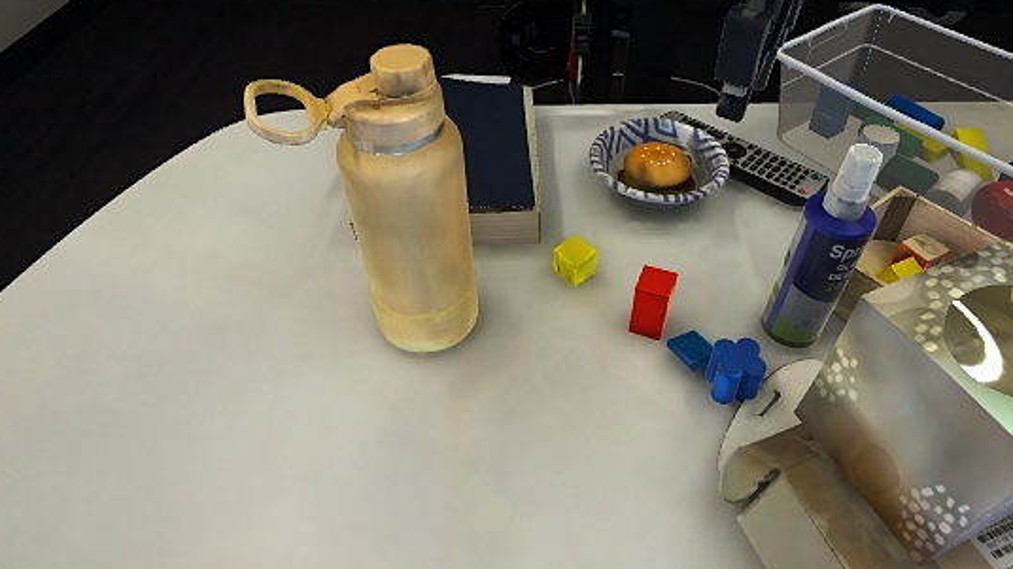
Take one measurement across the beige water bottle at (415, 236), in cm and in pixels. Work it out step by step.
Actual size ≈ 8.6 cm
Endpoints: (359, 246), (470, 227)
Size in pixels = √((470 − 359)² + (246 − 227)²) = 113 px
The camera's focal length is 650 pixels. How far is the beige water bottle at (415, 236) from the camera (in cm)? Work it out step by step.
Distance from the camera = focal length × actual size ÷ size in pixels = 650 × 8.6 ÷ 113 = 49.5 cm
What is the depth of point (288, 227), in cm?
69.4
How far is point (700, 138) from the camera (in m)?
0.74
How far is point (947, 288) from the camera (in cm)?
36.8
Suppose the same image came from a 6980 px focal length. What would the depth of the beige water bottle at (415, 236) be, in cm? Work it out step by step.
Distance from the camera = focal length × actual size ÷ size in pixels = 6980 × 8.6 ÷ 113 = 531.2 cm
